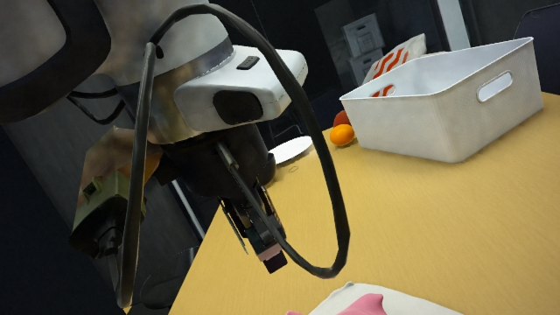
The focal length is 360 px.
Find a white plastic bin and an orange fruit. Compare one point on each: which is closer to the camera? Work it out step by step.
White plastic bin: at (464, 83), depth ≈ 69.2 cm
Orange fruit: at (346, 133), depth ≈ 109.7 cm
Compare the depths: 69.2 < 109.7
Closer: white plastic bin
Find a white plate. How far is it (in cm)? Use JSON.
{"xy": [290, 148], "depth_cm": 136.0}
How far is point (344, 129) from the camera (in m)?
1.104
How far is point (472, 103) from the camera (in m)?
0.709
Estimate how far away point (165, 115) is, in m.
0.236
